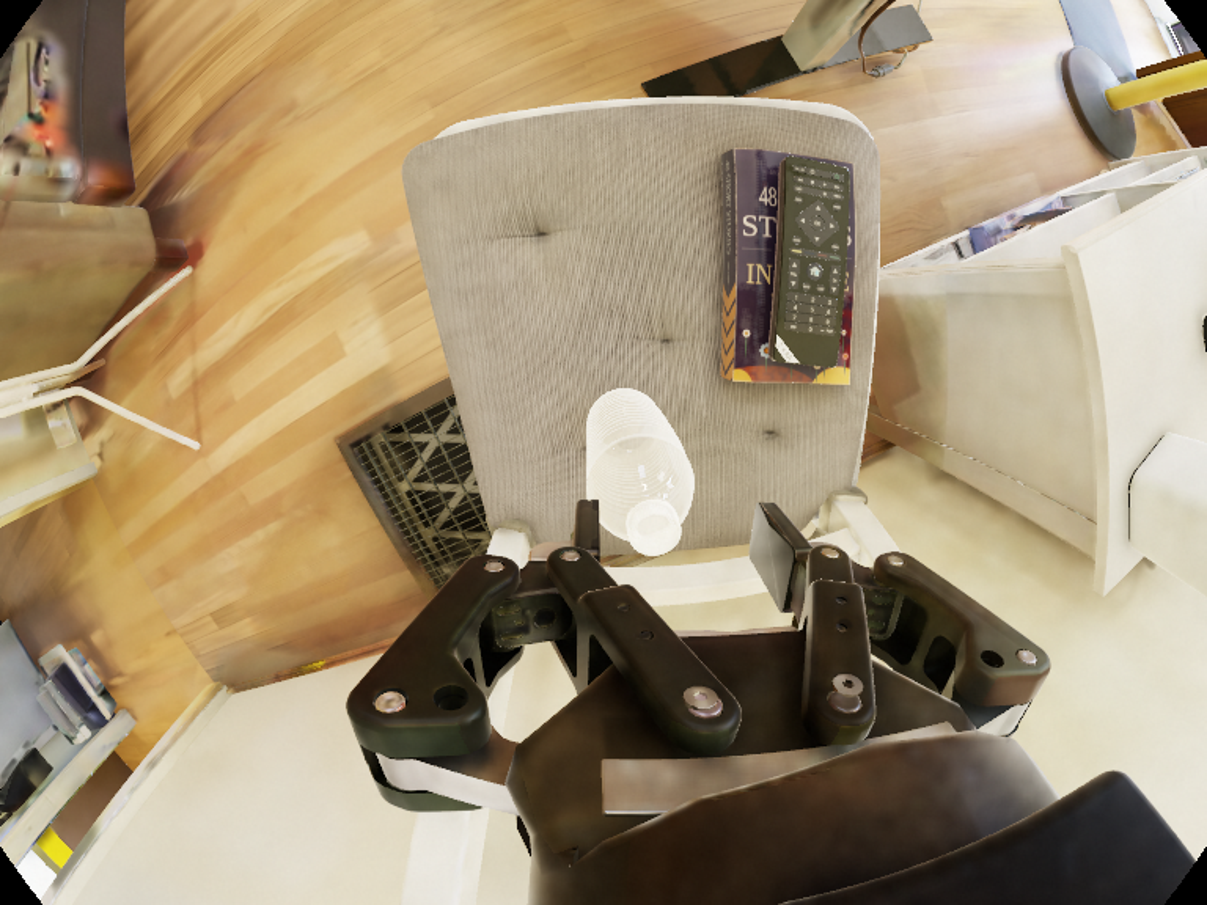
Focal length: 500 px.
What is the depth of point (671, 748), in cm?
6.4
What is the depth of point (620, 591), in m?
0.096
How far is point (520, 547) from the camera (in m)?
0.433
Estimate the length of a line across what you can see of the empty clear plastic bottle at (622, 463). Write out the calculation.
Actual size ≈ 6.2 cm
Edges: (586, 475), (681, 445)
Size in pixels = √((681 − 586)² + (475 − 445)²) = 100 px
